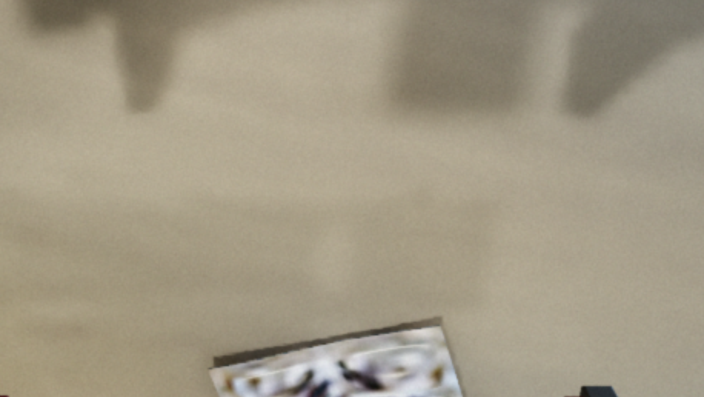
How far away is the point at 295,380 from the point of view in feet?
0.88

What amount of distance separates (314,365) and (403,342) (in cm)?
2.6

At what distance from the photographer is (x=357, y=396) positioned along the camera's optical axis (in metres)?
0.28

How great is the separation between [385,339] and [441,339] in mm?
15

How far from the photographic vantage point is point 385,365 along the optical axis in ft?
0.87

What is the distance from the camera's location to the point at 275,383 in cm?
26.9

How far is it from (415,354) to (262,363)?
4.2 centimetres

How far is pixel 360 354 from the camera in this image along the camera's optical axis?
26.7 cm

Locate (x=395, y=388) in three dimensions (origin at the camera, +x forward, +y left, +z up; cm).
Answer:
(26.8, -1.2, -5.2)

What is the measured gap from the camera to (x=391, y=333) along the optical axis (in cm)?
26.2

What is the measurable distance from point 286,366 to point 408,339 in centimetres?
3.4

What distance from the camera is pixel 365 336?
0.863 ft

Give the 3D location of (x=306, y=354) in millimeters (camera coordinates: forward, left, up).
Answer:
(266, 12, -43)

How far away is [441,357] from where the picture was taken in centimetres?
26.7

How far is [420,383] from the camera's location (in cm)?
26.7

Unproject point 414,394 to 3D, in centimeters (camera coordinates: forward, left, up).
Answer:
(27.7, -1.7, -5.5)
